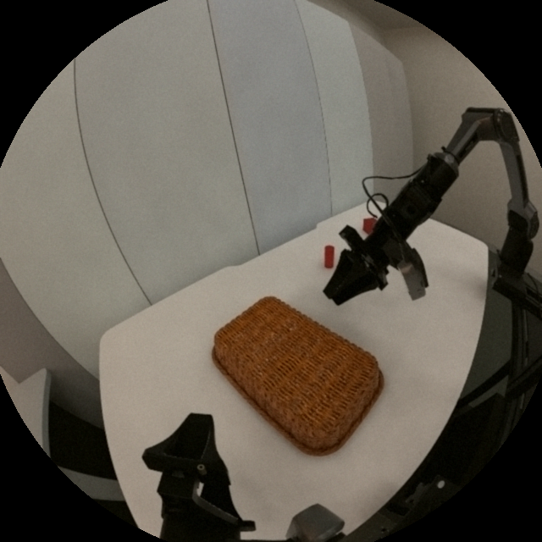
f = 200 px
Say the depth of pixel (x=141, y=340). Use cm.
It's 40.0 cm away.
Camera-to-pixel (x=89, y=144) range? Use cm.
Pixel (x=89, y=144) sits about 25.1 cm away.
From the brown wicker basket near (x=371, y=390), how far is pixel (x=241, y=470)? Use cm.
Roughly 22.3 cm.
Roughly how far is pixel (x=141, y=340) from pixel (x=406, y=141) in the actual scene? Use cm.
I'd say 182.8 cm.
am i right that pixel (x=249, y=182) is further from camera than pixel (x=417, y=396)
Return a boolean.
true
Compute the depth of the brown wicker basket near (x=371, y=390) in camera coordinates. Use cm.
The camera is 22.7 cm from the brown wicker basket near (x=371, y=390).
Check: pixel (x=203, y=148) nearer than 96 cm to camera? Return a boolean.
true
